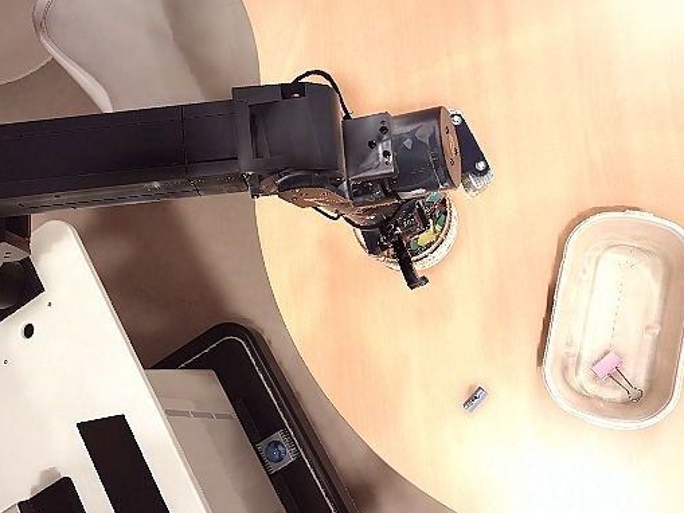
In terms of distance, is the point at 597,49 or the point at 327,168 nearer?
the point at 327,168

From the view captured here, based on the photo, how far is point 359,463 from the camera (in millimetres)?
1495

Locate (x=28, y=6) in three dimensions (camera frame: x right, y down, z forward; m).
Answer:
(-0.835, -0.668, 1.873)

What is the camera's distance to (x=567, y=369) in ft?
2.28

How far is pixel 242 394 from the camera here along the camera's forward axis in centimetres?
143.0

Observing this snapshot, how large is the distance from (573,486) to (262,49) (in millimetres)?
579

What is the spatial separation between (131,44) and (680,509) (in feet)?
2.77

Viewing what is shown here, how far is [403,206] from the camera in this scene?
0.60 m

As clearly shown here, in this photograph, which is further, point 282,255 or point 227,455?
point 227,455

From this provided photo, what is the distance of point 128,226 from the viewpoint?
171.9cm

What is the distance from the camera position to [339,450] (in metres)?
1.51

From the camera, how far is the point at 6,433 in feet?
2.78

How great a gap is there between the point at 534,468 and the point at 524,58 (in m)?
0.42

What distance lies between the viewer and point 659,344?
26.36 inches

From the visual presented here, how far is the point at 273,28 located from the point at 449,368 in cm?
44.0

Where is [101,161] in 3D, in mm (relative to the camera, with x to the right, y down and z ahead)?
(-156, -61, 457)

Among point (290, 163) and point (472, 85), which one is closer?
point (290, 163)
